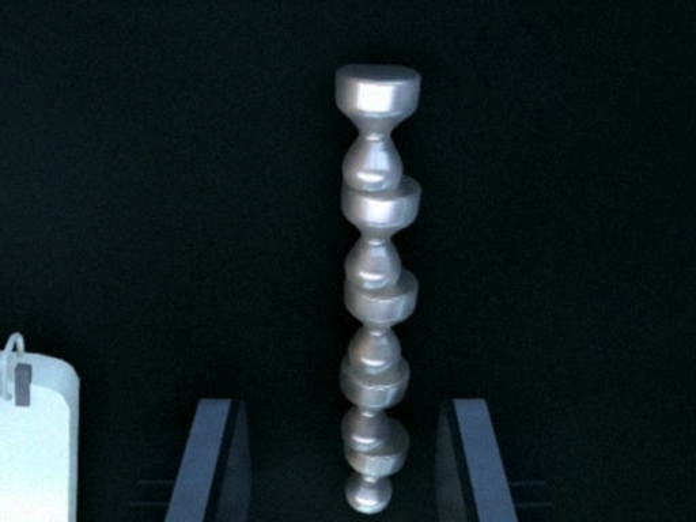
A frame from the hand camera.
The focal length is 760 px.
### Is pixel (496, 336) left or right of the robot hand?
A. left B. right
B

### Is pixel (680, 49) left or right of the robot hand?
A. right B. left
A

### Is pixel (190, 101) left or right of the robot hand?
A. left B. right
A

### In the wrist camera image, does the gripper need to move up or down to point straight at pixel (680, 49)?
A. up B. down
A

